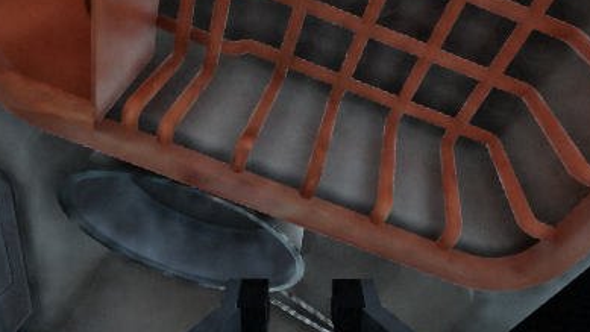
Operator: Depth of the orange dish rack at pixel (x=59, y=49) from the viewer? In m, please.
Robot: The camera is 0.119 metres from the orange dish rack at pixel (x=59, y=49).
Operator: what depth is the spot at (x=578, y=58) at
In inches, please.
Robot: Roughly 4.8 inches.
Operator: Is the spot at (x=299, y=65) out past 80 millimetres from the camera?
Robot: yes
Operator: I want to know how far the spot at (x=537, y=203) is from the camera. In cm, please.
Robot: Maybe 11.8 centimetres.
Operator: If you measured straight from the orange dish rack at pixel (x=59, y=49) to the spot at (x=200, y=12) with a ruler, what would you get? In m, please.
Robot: Just about 0.050 metres.
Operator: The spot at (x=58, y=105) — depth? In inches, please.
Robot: That's 4.1 inches.
